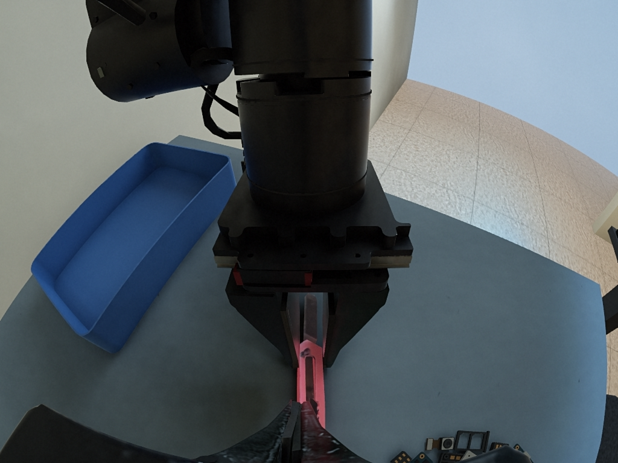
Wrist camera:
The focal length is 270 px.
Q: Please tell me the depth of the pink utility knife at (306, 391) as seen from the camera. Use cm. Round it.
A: The camera is 14 cm from the pink utility knife at (306, 391).
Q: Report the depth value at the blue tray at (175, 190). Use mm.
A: Roughly 266 mm.
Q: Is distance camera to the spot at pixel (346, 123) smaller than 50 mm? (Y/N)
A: N
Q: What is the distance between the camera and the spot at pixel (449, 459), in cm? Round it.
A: Roughly 11 cm.
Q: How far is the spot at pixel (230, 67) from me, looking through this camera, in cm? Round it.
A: Roughly 11 cm from the viewpoint.
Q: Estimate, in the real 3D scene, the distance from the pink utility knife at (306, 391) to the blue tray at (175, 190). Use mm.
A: ~236 mm
